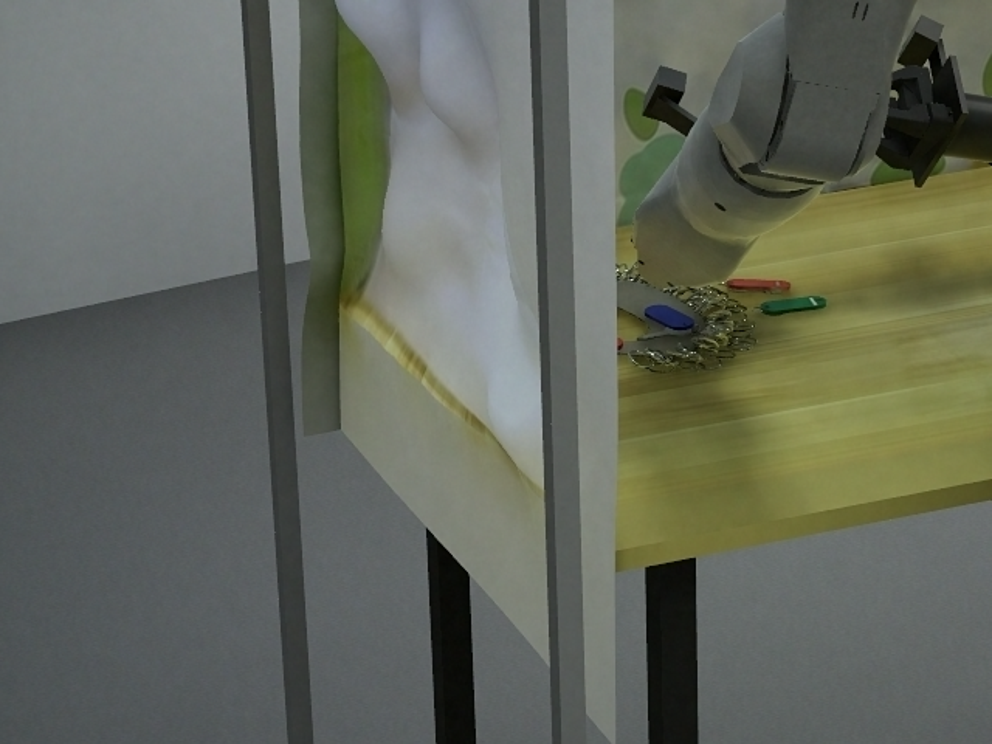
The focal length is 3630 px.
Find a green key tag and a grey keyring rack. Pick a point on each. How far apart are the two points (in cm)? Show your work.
Green key tag: at (809, 304), depth ≈ 314.5 cm
Grey keyring rack: at (648, 295), depth ≈ 317.6 cm
Gap across the image ≈ 13.9 cm
Depth gap = 317.6 − 314.5 = 3.1 cm
Distance = √(gap across the image² + depth gap²) = √(13.9² + 3.1²) = 14.2 cm
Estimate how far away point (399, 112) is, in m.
3.117
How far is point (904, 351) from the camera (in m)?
3.056
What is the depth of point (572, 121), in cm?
264.2
